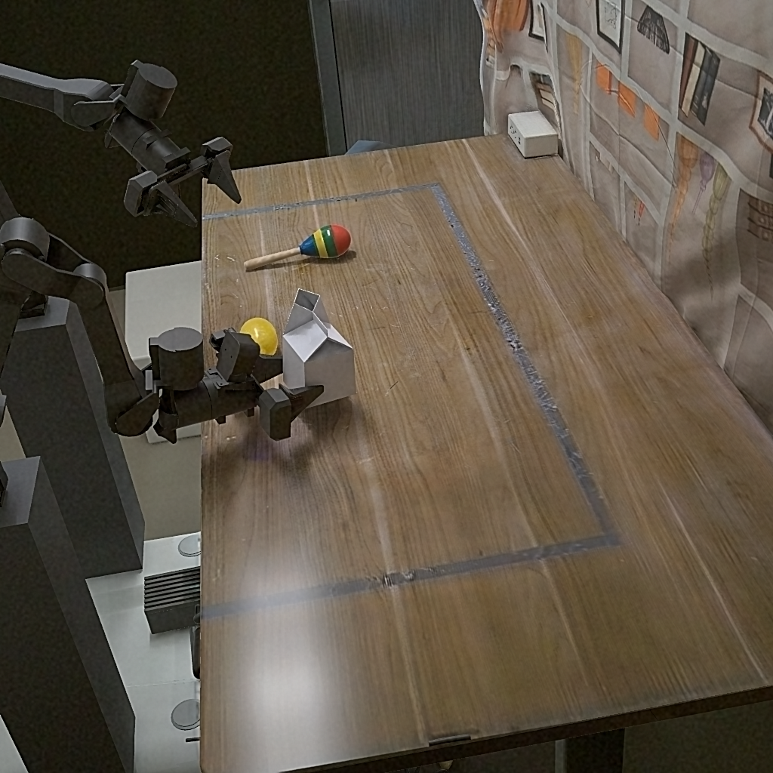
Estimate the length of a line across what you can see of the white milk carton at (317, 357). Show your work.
True size: about 15.3 cm
Edge pixels: (313, 292), (321, 403)
Apparent size = sqrt((321 - 313)^2 + (403 - 292)^2) = 111 px
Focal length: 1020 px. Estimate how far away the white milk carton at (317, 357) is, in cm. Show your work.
Distance = focal length * true size / apparent size = 1020 * 15.3 / 111 = 140.6 cm
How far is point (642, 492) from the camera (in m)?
1.26
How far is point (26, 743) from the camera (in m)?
1.55
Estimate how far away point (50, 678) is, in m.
1.48
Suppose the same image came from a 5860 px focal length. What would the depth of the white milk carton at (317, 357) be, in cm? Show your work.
Distance = focal length * true size / apparent size = 5860 * 15.3 / 111 = 807.7 cm
